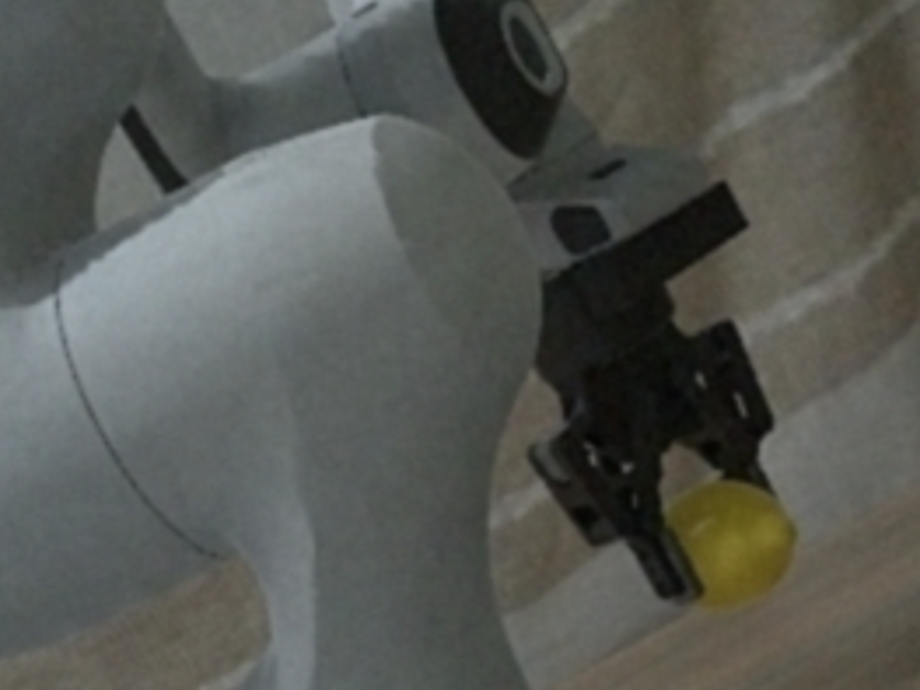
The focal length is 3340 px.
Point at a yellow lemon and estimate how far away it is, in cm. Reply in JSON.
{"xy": [753, 562], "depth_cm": 158.9}
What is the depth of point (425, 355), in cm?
99.3
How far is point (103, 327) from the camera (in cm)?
100.2
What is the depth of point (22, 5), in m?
1.011
